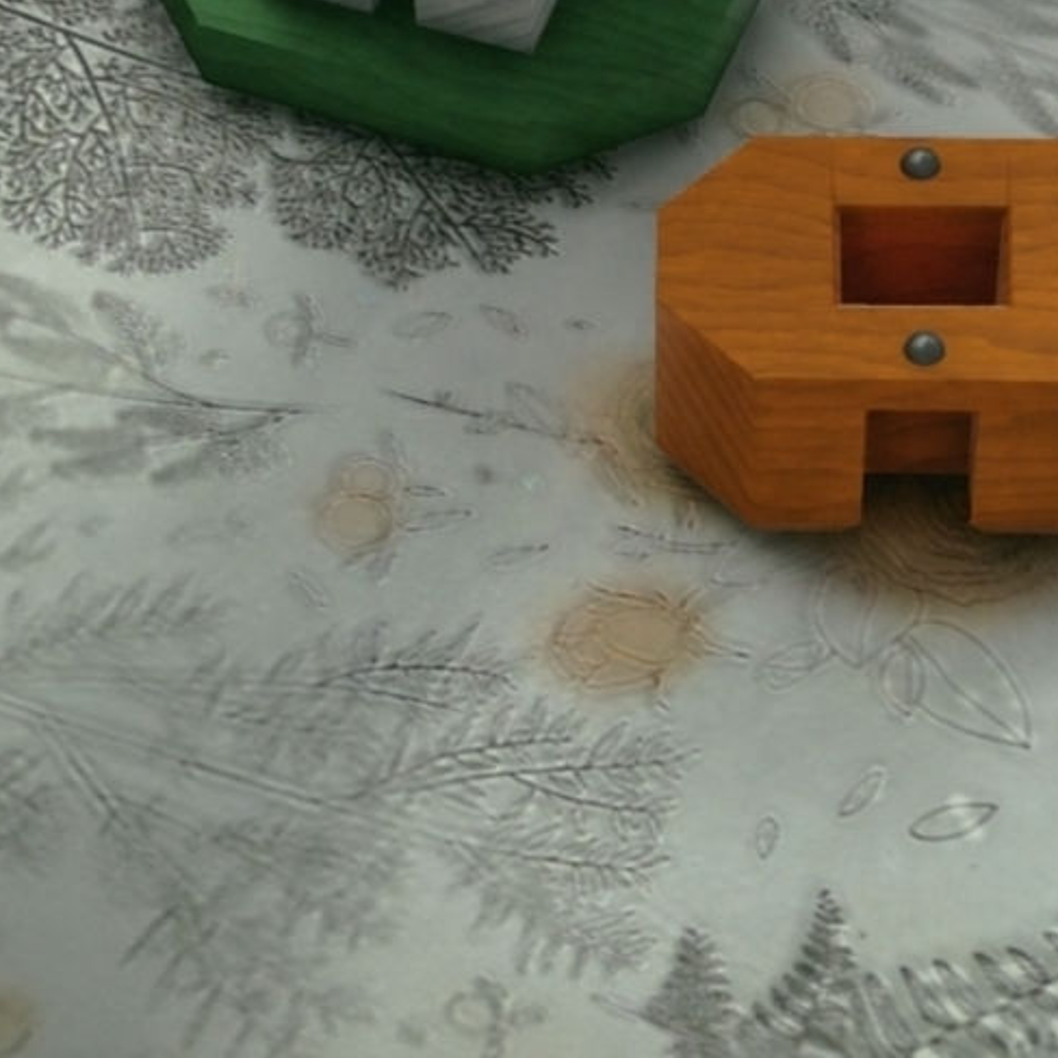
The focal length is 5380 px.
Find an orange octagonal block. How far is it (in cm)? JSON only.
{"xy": [840, 354], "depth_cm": 75.7}
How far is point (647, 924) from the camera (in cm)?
74.6
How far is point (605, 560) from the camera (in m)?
0.784
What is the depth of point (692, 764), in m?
0.763
